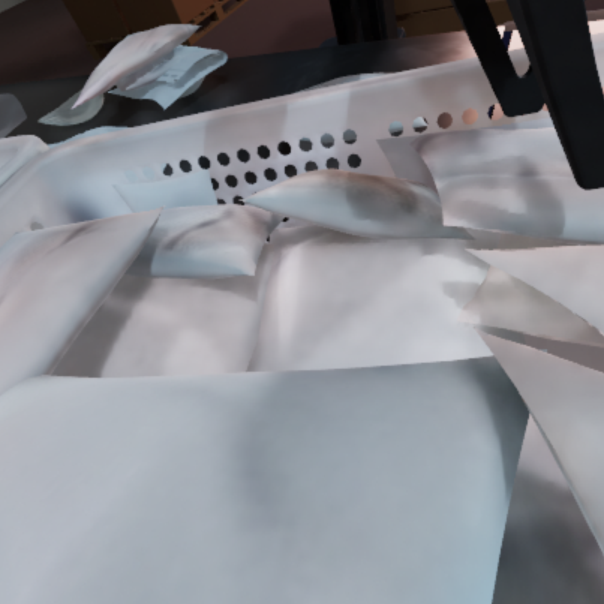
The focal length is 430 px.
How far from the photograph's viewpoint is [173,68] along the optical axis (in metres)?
0.544

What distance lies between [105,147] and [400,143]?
0.538 feet

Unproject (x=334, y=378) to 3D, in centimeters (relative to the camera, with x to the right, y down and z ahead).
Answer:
(0.8, 1.6, 9.5)

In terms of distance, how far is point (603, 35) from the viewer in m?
0.172

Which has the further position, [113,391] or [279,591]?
[113,391]

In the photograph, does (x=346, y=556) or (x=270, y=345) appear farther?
(x=270, y=345)

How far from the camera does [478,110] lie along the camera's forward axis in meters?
0.194

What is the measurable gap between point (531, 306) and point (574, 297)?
0.122 ft

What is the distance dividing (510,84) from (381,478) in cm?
16.7

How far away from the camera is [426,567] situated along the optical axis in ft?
0.211

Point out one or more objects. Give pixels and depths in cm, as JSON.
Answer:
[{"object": "white envelope", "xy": [186, 78], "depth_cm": 54.5}, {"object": "white pouch", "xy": [375, 215], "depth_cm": 17.3}]

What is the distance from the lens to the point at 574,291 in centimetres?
10.6

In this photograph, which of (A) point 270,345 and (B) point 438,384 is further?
(A) point 270,345

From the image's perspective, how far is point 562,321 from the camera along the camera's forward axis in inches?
5.43

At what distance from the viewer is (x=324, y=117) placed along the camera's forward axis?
21.1 cm

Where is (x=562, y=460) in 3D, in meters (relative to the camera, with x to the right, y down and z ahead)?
(0.037, 0.022, 0.059)

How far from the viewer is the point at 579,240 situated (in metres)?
0.132
